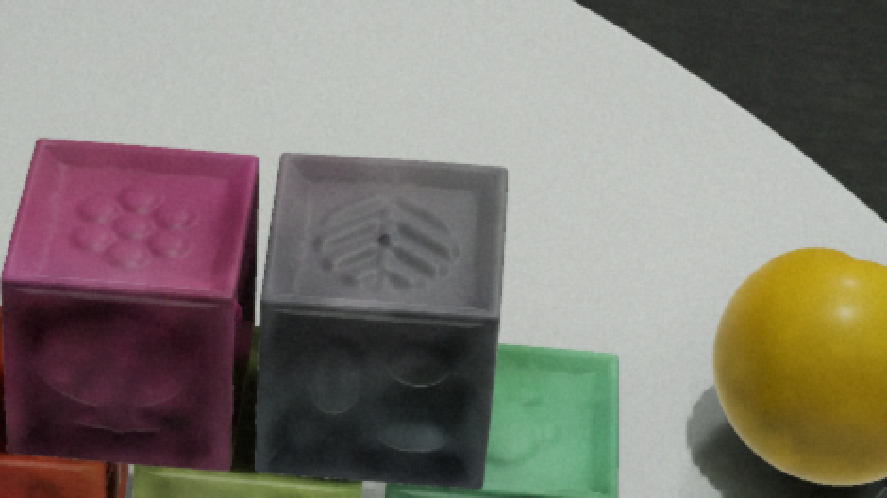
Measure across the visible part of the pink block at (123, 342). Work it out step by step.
Real size ≈ 7.4 cm
Opposite edges: (114, 461), (140, 145)
Size in pixels = √((140 − 114)² + (461 − 145)²) = 317 px
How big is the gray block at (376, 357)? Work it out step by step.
Real size ≈ 7.5 cm
Opposite edges: (368, 480), (391, 158)
Size in pixels = √((391 − 368)² + (480 − 158)²) = 323 px
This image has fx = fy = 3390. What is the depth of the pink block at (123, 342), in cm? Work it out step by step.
Distance from the camera = focal length × real size ÷ size in pixels = 3390 × 7.4 ÷ 317 = 79.1 cm
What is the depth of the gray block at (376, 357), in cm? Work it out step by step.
Distance from the camera = focal length × real size ÷ size in pixels = 3390 × 7.5 ÷ 323 = 78.7 cm
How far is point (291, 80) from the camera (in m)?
1.002
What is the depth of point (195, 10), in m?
1.029
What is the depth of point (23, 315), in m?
0.770
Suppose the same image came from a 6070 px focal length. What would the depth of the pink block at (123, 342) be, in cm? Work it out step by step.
Distance from the camera = focal length × real size ÷ size in pixels = 6070 × 7.4 ÷ 317 = 141.7 cm
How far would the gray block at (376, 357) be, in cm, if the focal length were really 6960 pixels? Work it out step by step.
Distance from the camera = focal length × real size ÷ size in pixels = 6960 × 7.5 ÷ 323 = 161.6 cm
